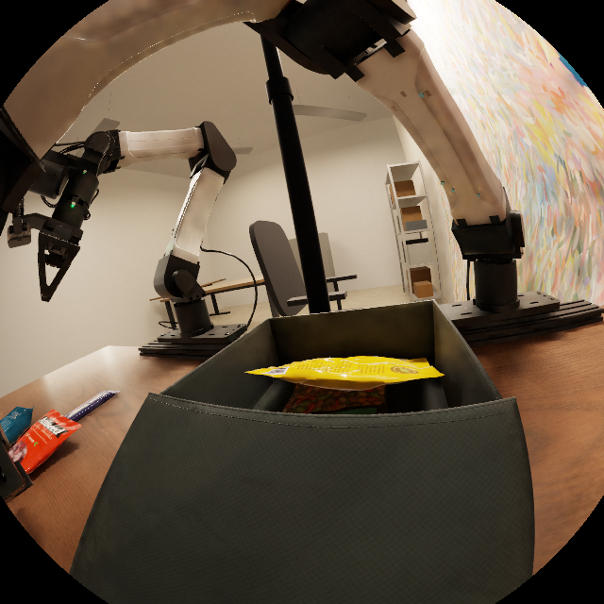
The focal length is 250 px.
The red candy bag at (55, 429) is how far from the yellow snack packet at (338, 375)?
33.4 cm.
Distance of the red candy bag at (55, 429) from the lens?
15.7 cm.
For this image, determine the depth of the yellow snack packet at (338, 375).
18.0 cm.
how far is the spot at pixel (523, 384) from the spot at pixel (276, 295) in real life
111.7 cm.
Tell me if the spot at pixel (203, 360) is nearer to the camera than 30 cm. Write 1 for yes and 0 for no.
0
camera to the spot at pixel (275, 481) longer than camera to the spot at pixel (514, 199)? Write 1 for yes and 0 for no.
0
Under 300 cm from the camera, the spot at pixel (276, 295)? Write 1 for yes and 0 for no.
1
